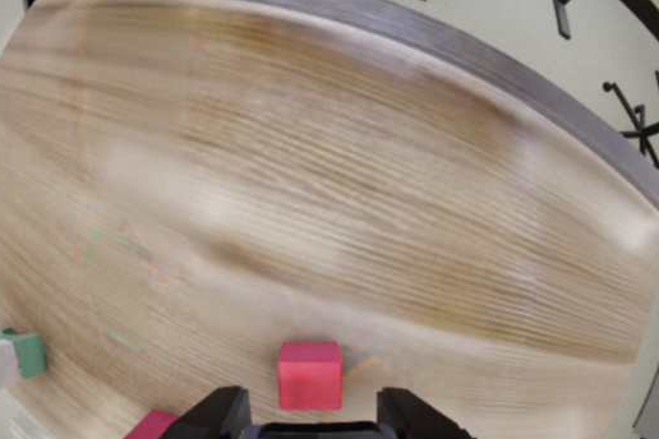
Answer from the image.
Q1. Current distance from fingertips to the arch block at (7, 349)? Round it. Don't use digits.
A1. twenty-two centimetres

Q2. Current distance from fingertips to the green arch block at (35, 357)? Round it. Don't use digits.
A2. twenty-two centimetres

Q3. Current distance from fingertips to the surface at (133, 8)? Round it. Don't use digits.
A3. thirty-one centimetres

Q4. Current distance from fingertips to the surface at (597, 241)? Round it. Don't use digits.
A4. twenty-five centimetres

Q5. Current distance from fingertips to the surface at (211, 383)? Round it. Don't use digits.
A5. eight centimetres

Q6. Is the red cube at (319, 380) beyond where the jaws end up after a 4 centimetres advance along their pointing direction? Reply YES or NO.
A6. NO

